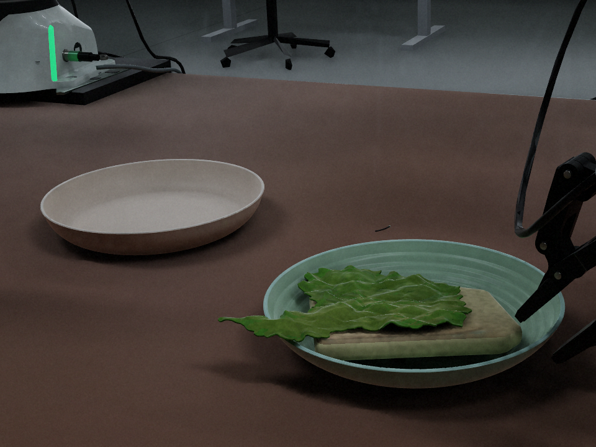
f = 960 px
Relative to the camera, pixel <379, 179> sits at a depth of 96.2 cm.
Between the beige dish at pixel <130, 192> and the green lettuce leaf at pixel <418, 306>, the object deeper in the scene is the beige dish.
The beige dish at pixel <130, 192> and pixel <137, 141> are 20.5 cm apart.
From the lens, pixel <195, 312> is about 70.0 cm away.
Going straight from pixel <254, 181> to the green lettuce leaf at pixel <418, 306> covers 31.9 cm.
Of pixel <254, 181> and pixel <218, 82>, the lower depth value goes to pixel <254, 181>.
In this image, the depth of pixel <544, 176> is roughly 94.9 cm.
